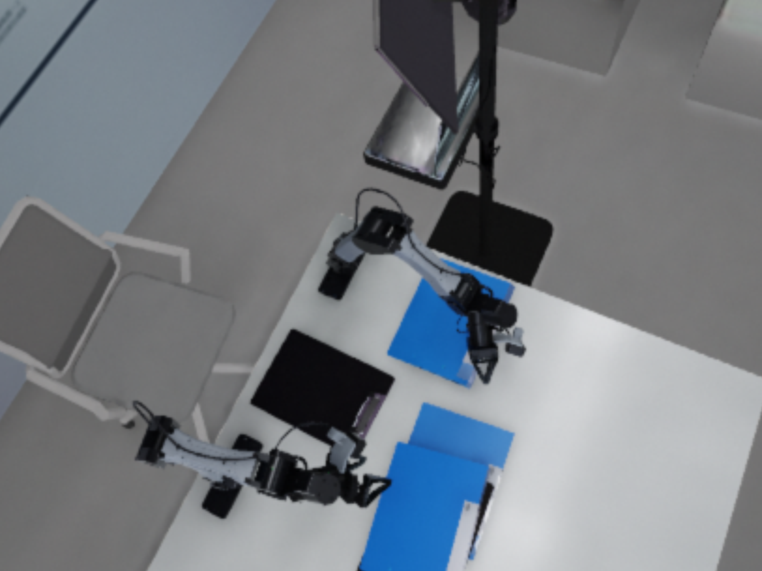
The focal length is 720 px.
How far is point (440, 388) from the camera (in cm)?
182.8
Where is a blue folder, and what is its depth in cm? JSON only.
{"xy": [487, 439], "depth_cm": 174.2}
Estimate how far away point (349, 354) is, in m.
1.900
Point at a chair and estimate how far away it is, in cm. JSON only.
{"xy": [145, 330], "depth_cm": 234.2}
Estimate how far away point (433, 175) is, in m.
1.922
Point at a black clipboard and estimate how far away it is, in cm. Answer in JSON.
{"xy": [296, 367], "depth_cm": 189.5}
